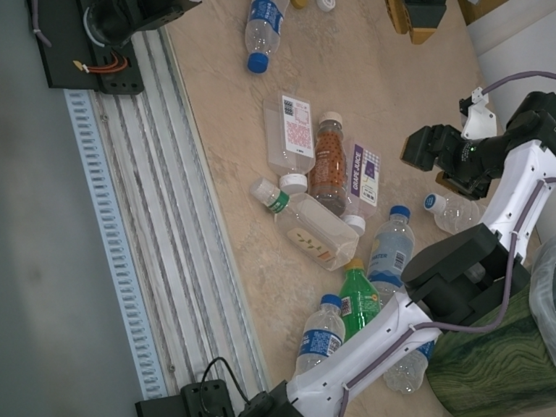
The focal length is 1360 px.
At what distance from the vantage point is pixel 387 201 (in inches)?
84.66

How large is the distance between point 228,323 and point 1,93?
435mm

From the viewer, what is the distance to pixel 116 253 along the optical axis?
177.0cm

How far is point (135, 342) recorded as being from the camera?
173.8 cm

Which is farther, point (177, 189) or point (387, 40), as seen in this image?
point (387, 40)

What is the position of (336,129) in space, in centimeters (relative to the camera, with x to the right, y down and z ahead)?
(8.8, -11.9, 206.8)

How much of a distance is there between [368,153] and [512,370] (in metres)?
0.403

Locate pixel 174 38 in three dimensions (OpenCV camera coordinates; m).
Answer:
(-0.151, -0.246, 1.977)

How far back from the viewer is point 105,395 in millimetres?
1677

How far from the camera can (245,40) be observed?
2073 millimetres

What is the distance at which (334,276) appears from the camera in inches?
79.17

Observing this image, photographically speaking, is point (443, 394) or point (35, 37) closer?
point (35, 37)

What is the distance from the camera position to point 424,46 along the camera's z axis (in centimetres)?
236.2

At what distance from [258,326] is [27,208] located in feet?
1.224

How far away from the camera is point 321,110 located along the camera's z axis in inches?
83.75

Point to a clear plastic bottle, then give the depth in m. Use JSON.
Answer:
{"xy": [287, 109], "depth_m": 2.017}

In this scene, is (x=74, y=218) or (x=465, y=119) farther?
(x=465, y=119)

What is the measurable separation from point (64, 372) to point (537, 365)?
2.205 ft
